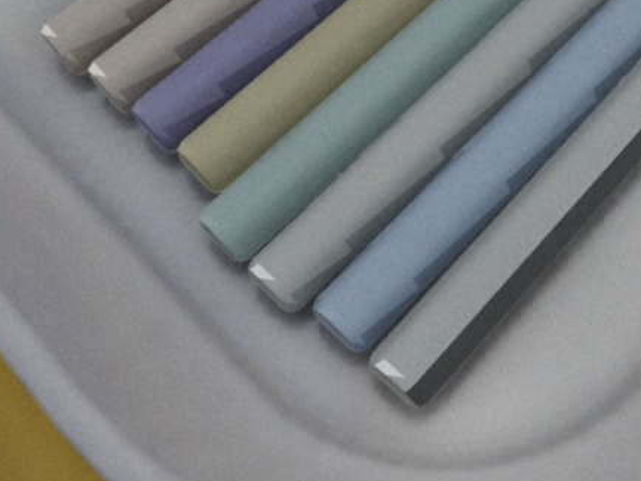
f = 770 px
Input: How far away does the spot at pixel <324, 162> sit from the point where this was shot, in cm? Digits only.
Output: 9.1
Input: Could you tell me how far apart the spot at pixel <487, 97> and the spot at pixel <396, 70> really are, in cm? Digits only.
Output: 1.1
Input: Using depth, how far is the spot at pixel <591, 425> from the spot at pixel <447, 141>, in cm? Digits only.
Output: 3.5
